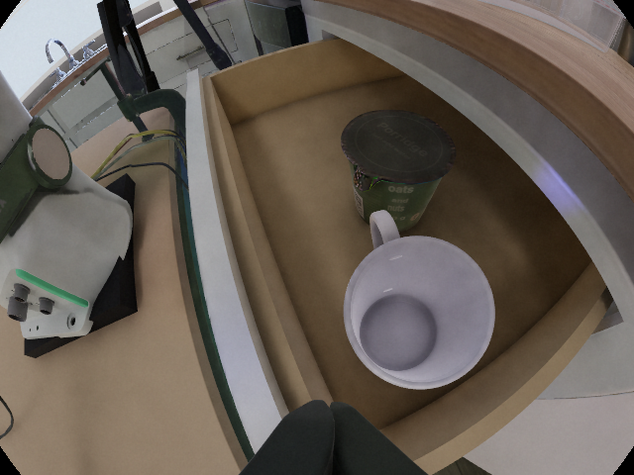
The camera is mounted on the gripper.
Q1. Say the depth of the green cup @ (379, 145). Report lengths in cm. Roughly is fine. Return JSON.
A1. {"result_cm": 19}

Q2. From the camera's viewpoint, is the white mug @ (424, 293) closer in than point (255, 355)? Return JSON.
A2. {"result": false}

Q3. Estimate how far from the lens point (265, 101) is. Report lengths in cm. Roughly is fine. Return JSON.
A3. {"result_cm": 36}

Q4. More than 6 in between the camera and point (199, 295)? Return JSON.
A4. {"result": true}

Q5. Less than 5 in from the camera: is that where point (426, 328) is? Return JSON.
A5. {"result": false}

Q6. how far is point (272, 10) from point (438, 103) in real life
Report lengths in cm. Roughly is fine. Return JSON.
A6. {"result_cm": 34}

